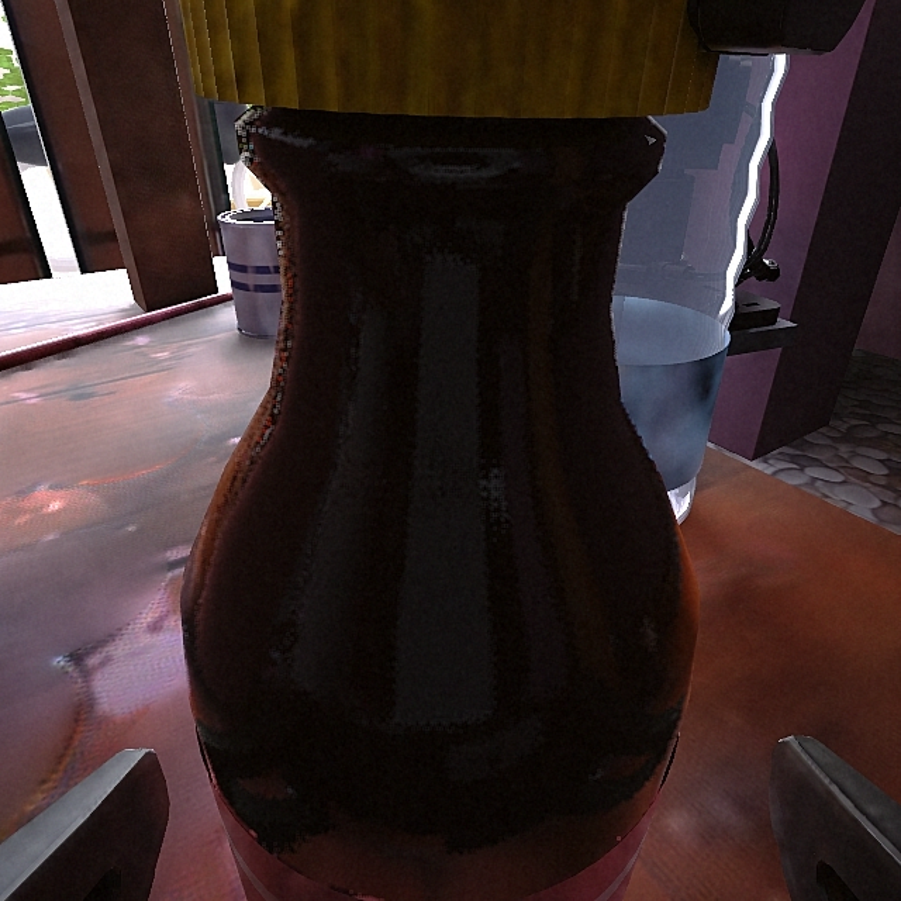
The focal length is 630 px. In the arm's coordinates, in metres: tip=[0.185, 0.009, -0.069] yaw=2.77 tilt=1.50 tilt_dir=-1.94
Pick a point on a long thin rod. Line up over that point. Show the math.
Long thin rod: pixel (26, 356)
Where the gripper would land: (463, 859)
Gap right in the picture ≈ -0.223 m
Gap up in the picture ≈ 0.242 m
Picture right, in the arm's axes = (cos(yaw), sin(yaw)) = (cos(2.77), sin(2.77)) = (-0.932, 0.363)
Picture up, in the arm's axes = (-sin(yaw), cos(yaw)) = (-0.363, -0.932)
Move = gap right × picture right + gap up × picture up = -0.223 × (-0.932, 0.363) + 0.242 × (-0.363, -0.932) = (0.120, -0.306) m
New position = tip + move = (0.185, 0.009) + (0.120, -0.306) = (0.305, -0.297) m
Distance to move = √(0.120² + (-0.306)²) = 0.329 m
Lined up before moving (within 0.02 m)? 0.329 ≥ 0.02, so no
